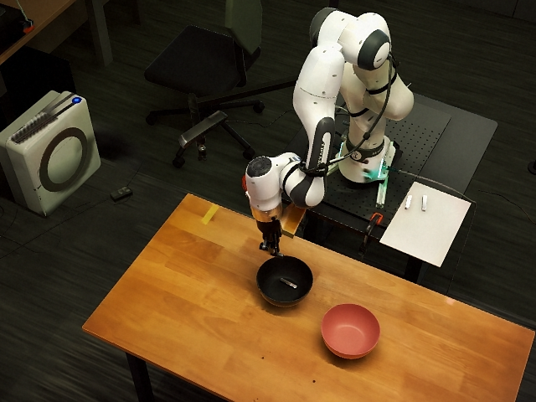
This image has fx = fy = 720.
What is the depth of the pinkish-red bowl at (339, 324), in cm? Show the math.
Actual size ≈ 17.5 cm
Opposite edges: (329, 309), (370, 351)
Size in pixels = √((370 − 329)² + (351 − 309)²) = 59 px
Distance from the camera = focal length × actual size / size in pixels = 720 × 17.5 / 59 = 213.6 cm
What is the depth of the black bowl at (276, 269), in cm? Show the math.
Actual size ≈ 17.2 cm
Opposite edges: (256, 280), (313, 280)
Size in pixels = 313 − 256 = 57 px
Distance from the camera = focal length × actual size / size in pixels = 720 × 17.2 / 57 = 217.3 cm
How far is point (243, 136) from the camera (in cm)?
371.3
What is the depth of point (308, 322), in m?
2.124
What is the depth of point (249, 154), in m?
3.561
